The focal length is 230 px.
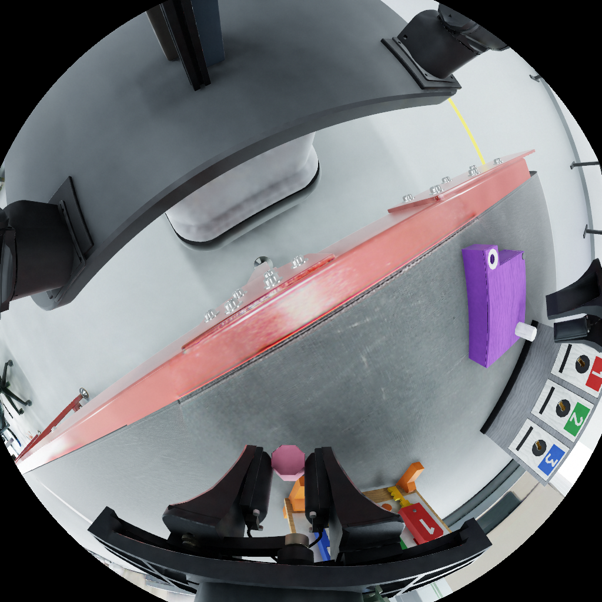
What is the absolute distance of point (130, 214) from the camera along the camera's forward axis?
0.557 feet

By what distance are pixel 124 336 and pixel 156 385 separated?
3.373ft

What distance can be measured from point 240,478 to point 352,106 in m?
0.33

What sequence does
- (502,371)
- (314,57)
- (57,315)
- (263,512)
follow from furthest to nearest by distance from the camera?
(57,315), (502,371), (314,57), (263,512)

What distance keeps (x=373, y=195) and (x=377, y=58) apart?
819 millimetres

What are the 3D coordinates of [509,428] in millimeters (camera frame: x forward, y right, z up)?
(219, 346, -212)

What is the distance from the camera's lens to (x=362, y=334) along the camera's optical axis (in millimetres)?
181

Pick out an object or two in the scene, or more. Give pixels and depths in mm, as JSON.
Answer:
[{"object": "peg", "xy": [288, 469], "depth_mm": 100}, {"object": "purple box", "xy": [504, 296], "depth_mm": 168}]

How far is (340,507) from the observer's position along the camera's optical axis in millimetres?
65

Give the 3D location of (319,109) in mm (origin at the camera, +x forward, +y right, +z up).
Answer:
(178, 19, 201)

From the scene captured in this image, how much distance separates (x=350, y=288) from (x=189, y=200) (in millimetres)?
377

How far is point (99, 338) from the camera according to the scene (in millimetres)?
841

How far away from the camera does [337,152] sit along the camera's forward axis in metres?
0.86

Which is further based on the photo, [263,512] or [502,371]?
[502,371]

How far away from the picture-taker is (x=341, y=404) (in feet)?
0.63

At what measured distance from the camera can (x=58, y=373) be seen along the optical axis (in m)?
0.81

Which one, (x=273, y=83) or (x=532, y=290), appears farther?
(x=532, y=290)

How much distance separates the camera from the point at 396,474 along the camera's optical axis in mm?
244
